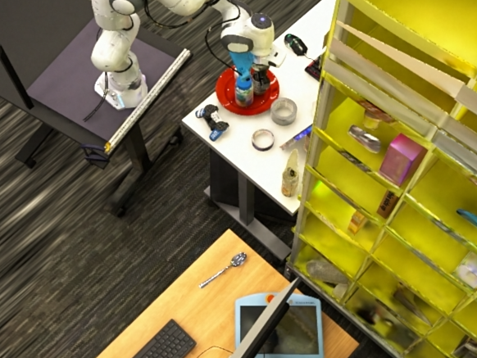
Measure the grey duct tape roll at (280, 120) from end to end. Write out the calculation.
Real size ≈ 11.5 cm
Opposite edges: (283, 97), (283, 126)
Apparent size = 126 − 97 = 29 px
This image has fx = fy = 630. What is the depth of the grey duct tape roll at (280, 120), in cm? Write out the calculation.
Distance = focal length × real size / apparent size = 630 × 11.5 / 29 = 249.8 cm
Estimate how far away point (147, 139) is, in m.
3.320
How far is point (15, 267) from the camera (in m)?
3.013
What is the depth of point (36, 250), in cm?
305.1
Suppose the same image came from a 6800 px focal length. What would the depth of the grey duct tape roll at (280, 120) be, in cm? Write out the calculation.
Distance = focal length × real size / apparent size = 6800 × 11.5 / 29 = 2696.6 cm
